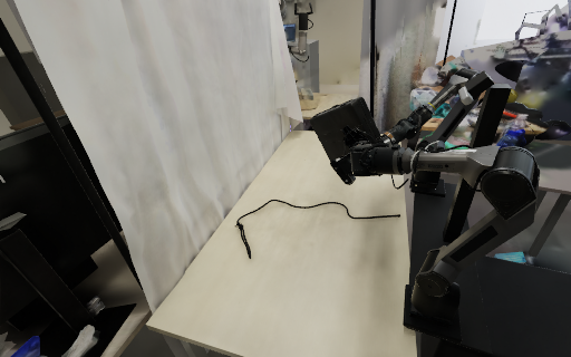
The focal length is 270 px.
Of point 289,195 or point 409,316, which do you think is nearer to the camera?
point 409,316

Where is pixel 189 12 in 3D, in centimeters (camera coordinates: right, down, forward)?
(-29.7, -50.9, 83.6)

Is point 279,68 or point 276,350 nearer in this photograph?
point 276,350

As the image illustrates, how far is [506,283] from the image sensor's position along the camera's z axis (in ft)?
3.311

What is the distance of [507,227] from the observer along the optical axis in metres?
0.459

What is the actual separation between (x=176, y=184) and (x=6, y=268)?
16.53 inches

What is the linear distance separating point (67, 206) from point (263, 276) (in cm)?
57.6

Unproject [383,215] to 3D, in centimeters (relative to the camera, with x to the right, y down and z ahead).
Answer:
(37.5, 14.4, 104.6)

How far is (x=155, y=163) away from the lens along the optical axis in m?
0.744

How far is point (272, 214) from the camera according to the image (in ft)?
3.679

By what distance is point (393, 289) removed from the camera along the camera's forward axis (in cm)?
79.0

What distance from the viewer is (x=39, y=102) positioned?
21.15 inches

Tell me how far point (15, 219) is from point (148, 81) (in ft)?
1.390

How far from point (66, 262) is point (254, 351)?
0.554 metres

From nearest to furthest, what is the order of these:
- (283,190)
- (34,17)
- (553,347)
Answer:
(34,17), (553,347), (283,190)

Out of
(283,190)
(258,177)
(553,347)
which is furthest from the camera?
(258,177)

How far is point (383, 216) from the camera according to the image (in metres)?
1.044

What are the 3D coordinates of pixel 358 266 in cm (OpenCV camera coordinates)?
(23.4, 28.0, 87.0)

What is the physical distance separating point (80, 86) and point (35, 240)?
401 millimetres

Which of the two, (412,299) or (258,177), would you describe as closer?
(412,299)

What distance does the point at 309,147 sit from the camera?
161.0cm

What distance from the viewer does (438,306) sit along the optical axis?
2.073 ft

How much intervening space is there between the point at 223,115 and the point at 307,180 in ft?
1.634
